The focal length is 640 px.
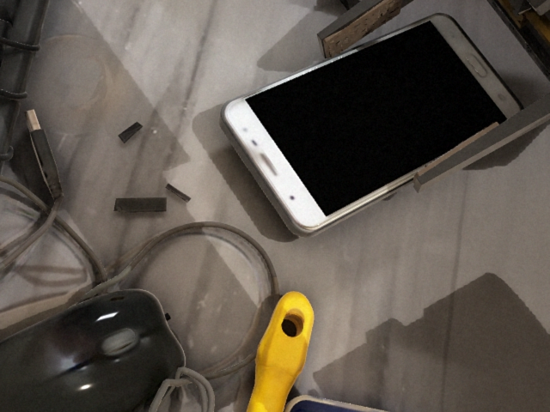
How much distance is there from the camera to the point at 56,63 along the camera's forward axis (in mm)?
330

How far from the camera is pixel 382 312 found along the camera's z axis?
319 millimetres

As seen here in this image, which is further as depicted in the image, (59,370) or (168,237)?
(168,237)

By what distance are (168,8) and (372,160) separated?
14.3cm

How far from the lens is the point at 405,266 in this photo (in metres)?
0.331

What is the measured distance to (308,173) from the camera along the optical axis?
0.311 metres

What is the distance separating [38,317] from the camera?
0.932 feet

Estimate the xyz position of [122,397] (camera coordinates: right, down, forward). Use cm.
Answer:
(-6.0, 7.5, 25.2)

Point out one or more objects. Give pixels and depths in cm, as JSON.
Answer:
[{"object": "white phone", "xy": [381, 106], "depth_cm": 33.4}, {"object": "black strip", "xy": [132, 202], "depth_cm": 31.0}, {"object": "yellow screwdriver", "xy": [282, 350], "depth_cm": 28.7}, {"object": "black usb cable", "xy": [45, 168], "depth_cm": 29.3}]

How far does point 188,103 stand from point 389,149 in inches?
4.21

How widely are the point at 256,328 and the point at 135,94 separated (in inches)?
5.31

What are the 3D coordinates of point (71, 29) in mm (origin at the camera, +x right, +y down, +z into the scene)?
(-107, -93, 339)

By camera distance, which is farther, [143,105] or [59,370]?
[143,105]

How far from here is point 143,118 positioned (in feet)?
1.081

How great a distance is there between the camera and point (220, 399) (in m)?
0.288

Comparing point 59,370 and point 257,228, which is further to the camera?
point 257,228

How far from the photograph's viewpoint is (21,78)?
305 mm

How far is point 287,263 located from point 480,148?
4.20 inches
